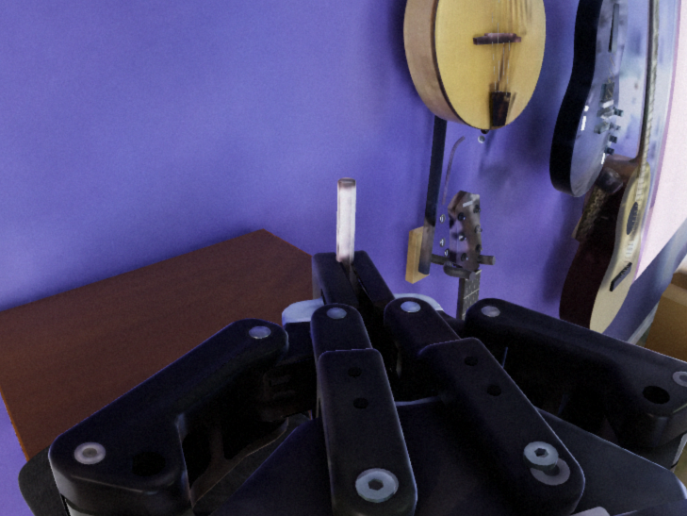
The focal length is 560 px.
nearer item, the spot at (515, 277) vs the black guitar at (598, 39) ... the black guitar at (598, 39)
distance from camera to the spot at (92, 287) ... 21.8 inches
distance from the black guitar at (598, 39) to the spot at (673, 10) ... 26.6 inches
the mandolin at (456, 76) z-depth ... 27.6 inches
